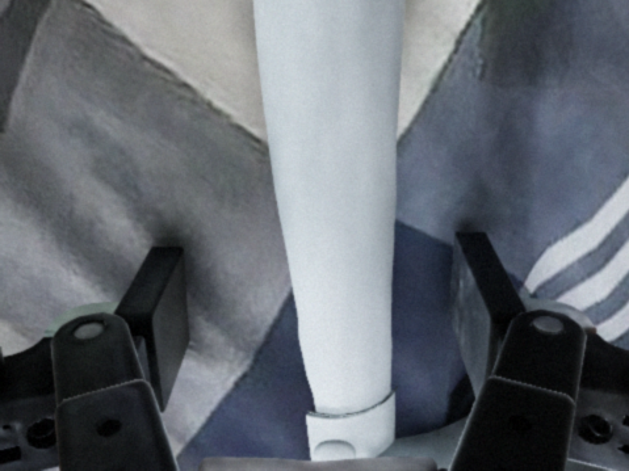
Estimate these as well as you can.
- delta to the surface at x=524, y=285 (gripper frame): 5 centimetres right, 1 centimetre down, 1 centimetre forward
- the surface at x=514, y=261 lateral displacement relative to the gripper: 5 centimetres right
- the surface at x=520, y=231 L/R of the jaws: right
